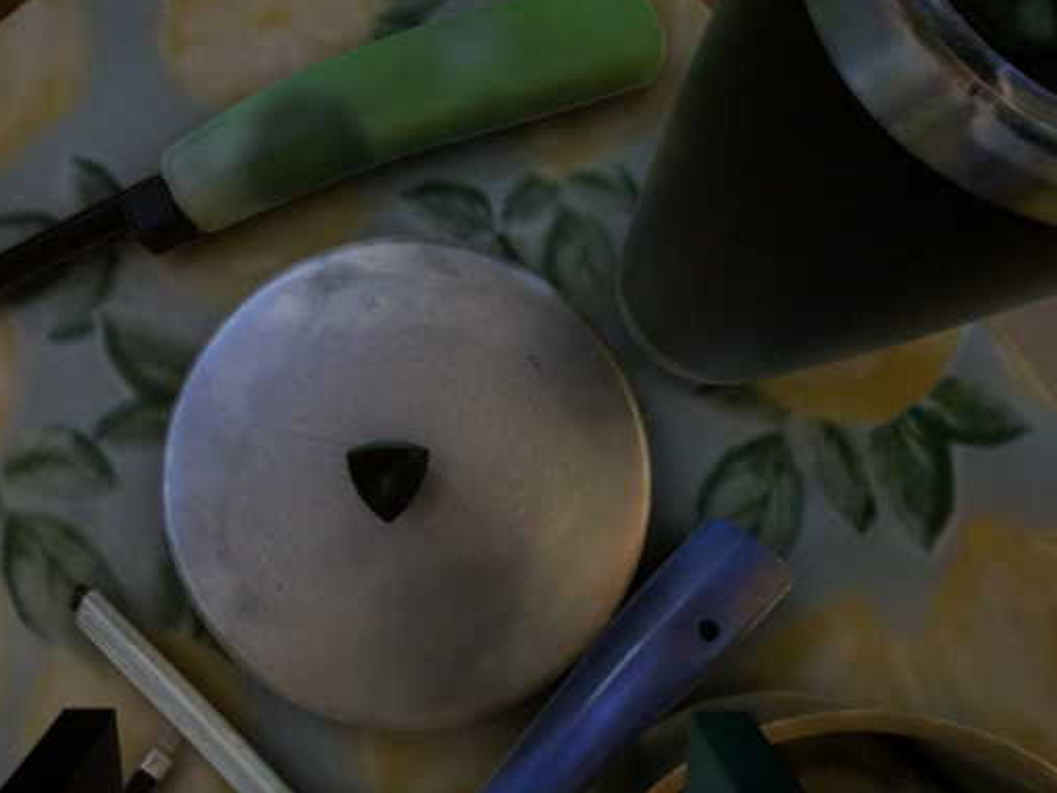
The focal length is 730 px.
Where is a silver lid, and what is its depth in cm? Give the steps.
Position in the image: (435, 408)
Opposite edges: (405, 235), (405, 730)
Size in the image = 730 - 235 = 495 px
Real size: about 15.5 cm
Depth = focal length * real size / size in the image = 730 * 15.5 / 495 = 22.9 cm
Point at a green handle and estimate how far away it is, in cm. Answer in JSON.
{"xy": [444, 73], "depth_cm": 23.6}
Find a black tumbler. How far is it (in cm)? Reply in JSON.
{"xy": [931, 219], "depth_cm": 9.9}
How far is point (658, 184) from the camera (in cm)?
16.9
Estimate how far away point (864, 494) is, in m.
0.240
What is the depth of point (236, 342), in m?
0.233
